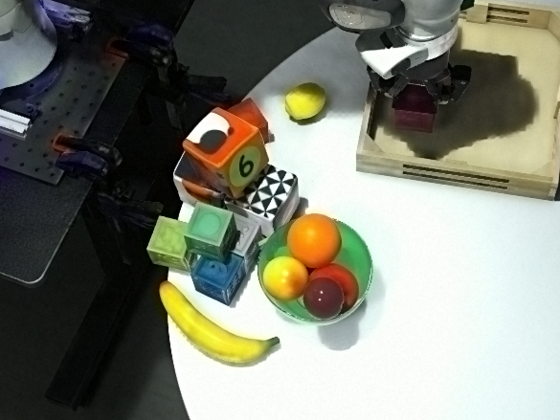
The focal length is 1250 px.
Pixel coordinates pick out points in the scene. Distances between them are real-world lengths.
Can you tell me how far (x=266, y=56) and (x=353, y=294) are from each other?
1224mm

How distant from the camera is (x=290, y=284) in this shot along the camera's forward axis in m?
1.63

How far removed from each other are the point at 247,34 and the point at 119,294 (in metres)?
0.72

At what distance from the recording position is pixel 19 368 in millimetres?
2481

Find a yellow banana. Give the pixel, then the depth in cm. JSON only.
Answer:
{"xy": [252, 349], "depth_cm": 166.3}

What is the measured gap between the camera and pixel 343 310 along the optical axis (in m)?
1.66

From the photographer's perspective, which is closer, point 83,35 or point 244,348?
point 244,348

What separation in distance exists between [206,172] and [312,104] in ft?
0.75

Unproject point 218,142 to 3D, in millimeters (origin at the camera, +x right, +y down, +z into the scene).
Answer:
(-81, -90, 1645)

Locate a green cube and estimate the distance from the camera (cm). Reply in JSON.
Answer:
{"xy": [207, 233], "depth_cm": 165.8}

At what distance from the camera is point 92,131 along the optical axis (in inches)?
71.96

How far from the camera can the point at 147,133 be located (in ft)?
8.90

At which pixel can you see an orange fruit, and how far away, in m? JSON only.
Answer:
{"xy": [320, 235], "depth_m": 1.631}

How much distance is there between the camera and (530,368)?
1.66 m

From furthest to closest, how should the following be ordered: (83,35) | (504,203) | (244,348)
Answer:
1. (83,35)
2. (504,203)
3. (244,348)

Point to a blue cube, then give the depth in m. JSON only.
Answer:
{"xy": [218, 284], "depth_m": 1.680}

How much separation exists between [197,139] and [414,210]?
337 mm

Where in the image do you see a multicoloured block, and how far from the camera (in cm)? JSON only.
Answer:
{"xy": [217, 143], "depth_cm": 164.4}

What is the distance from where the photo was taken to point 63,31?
1899 mm

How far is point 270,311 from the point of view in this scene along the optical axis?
1718mm

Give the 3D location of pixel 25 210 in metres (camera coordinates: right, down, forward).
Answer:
(-0.364, 0.000, 1.773)
